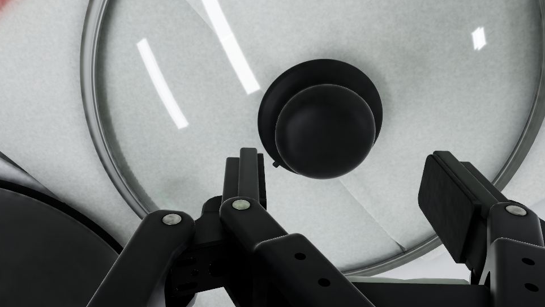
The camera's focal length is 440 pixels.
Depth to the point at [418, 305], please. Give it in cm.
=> 9.3 cm
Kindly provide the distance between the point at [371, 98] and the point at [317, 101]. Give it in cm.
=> 3.4 cm
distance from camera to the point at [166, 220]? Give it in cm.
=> 11.3 cm
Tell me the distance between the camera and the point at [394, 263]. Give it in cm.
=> 28.2 cm
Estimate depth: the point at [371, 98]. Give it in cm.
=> 20.9 cm
